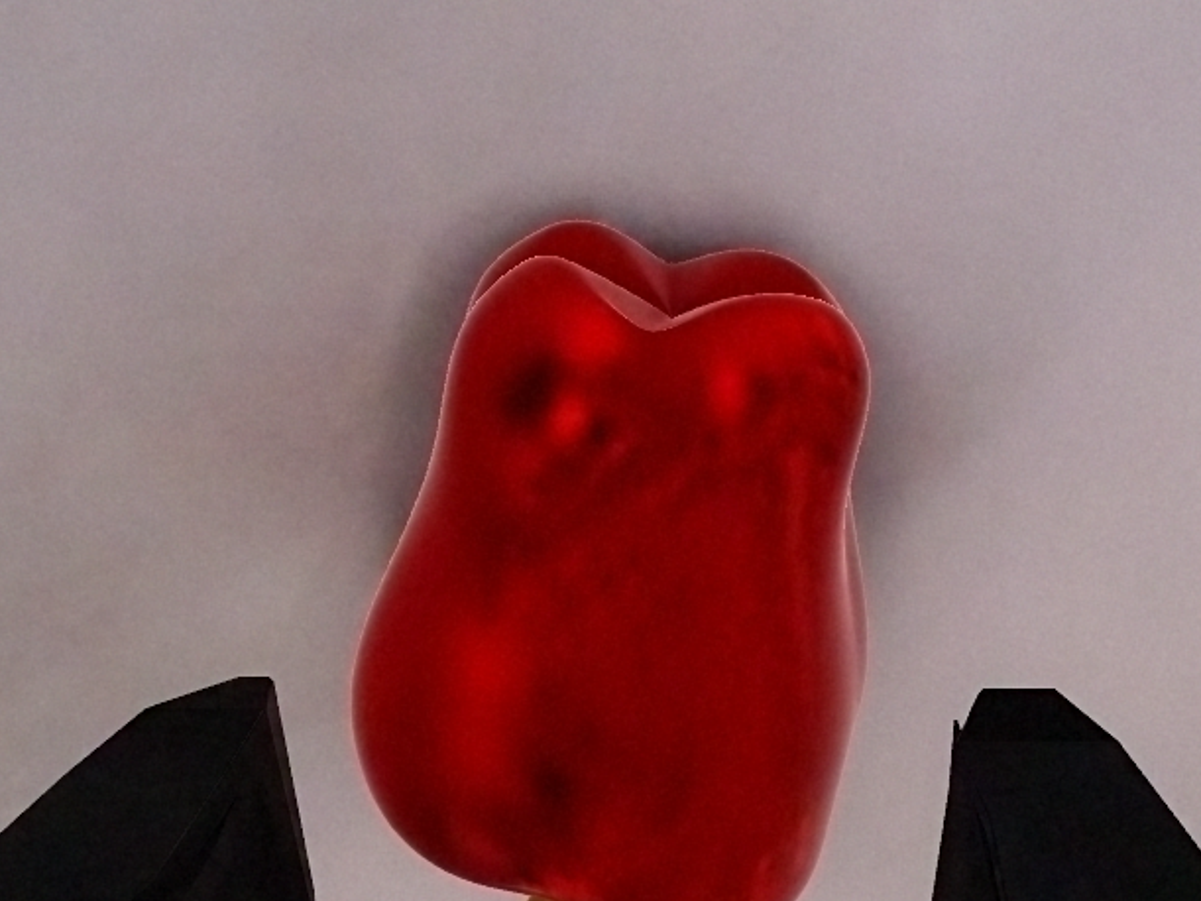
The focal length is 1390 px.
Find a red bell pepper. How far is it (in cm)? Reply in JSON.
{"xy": [596, 620], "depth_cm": 11.3}
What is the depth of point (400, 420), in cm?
14.9
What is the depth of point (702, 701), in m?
0.113
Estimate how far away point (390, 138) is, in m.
0.133
